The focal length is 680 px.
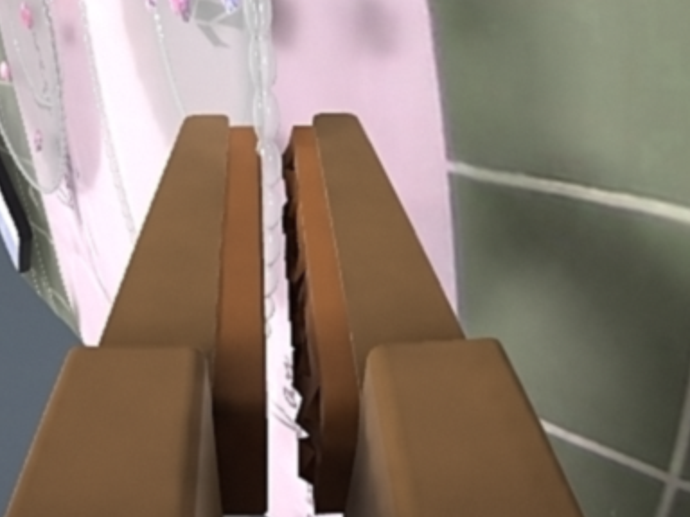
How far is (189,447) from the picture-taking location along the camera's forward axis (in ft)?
0.091

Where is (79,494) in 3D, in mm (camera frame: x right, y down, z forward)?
(-10, 10, 25)

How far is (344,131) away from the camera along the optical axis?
0.061m

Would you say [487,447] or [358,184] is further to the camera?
[358,184]

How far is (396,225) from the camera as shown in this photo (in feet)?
0.162

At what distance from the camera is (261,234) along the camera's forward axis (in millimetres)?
49

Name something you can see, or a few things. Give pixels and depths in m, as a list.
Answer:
- smartphone (18, 232): 0.387 m

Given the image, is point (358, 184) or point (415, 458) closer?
point (415, 458)

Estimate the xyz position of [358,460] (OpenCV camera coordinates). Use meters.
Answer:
(0.001, 0.011, 0.037)

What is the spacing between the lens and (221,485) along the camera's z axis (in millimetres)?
40

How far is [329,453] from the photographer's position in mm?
38

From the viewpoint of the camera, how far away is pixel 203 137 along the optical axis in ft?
0.194

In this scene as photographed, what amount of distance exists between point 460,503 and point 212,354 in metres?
0.017

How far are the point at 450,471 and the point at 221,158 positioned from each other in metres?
0.037

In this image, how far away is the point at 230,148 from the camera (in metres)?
0.059

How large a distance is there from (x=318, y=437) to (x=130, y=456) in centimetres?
1.5

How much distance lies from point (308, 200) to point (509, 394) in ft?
0.088
